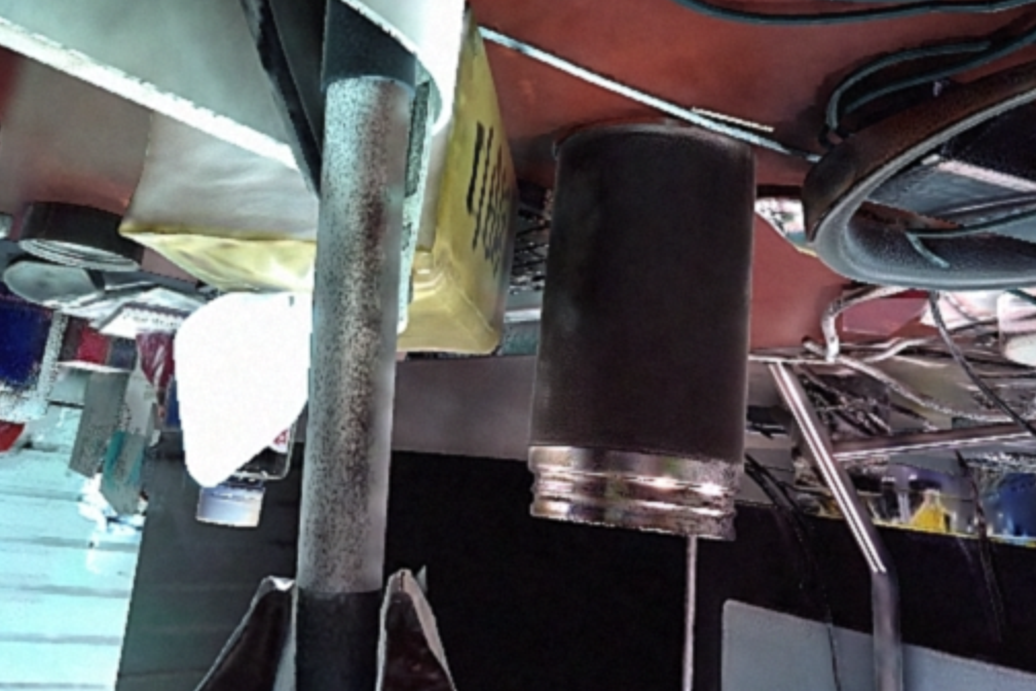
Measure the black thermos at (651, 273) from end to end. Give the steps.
True span ≈ 14.9 cm
Opposite edges: (629, 528), (665, 117)
Span in pixels = sqrt((665 - 629)^2 + (528 - 117)^2) = 413 px
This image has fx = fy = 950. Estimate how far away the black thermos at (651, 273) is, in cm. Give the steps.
Distance = focal length * true span / span in pixels = 950 * 14.9 / 413 = 34.3 cm
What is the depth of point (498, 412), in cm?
50.8
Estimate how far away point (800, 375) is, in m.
0.883
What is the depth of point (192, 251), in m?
0.299
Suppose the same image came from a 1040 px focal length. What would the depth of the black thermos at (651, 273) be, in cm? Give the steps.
Distance = focal length * true span / span in pixels = 1040 * 14.9 / 413 = 37.5 cm
